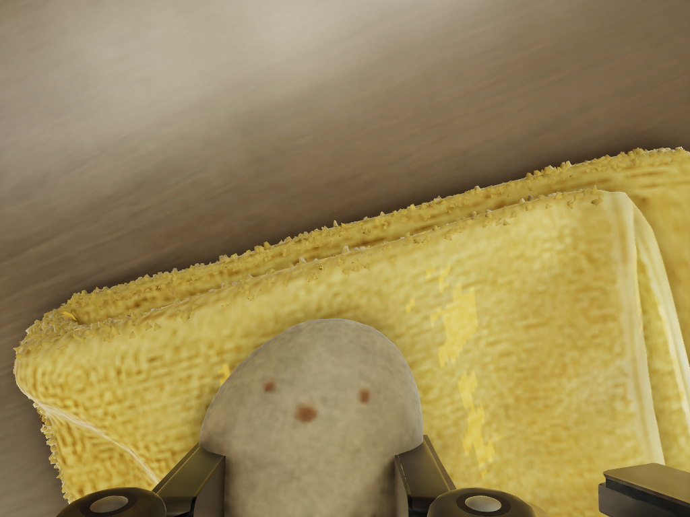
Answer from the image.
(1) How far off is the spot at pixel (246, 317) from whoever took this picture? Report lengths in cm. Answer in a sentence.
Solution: Seen from the camera, the spot at pixel (246, 317) lies at a depth of 12.3cm.
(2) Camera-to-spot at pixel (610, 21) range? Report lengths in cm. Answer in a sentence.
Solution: The scene depth at the spot at pixel (610, 21) is 15.1cm.
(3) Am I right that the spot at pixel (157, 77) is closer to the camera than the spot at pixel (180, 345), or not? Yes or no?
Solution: no
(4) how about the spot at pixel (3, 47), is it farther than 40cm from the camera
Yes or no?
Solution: no
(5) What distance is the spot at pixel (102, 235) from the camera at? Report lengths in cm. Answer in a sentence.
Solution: The camera is separated from the spot at pixel (102, 235) by 15.5cm.
